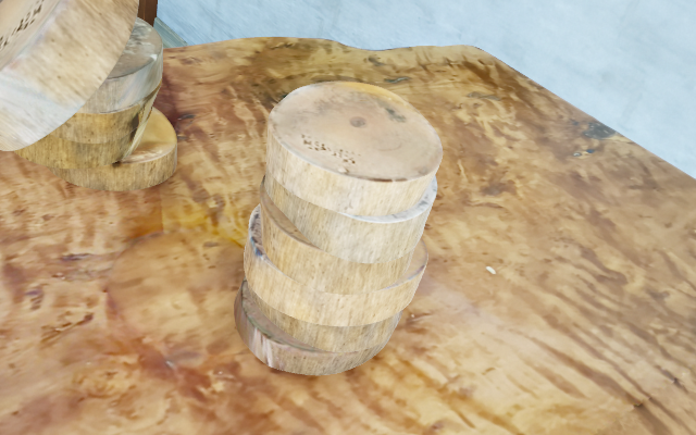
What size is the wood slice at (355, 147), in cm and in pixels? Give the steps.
Real size ≈ 6.8 cm
Opposite edges: (267, 133), (440, 162)
Size in pixels = √((440 - 267)² + (162 - 133)²) = 175 px
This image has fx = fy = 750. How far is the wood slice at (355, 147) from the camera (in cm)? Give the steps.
Depth = focal length × real size / size in pixels = 750 × 6.8 / 175 = 29.1 cm
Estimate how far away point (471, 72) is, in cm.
62.7
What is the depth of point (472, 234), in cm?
45.4
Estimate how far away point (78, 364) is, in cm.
32.2
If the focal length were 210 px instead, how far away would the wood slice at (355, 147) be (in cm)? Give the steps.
Depth = focal length × real size / size in pixels = 210 × 6.8 / 175 = 8.2 cm
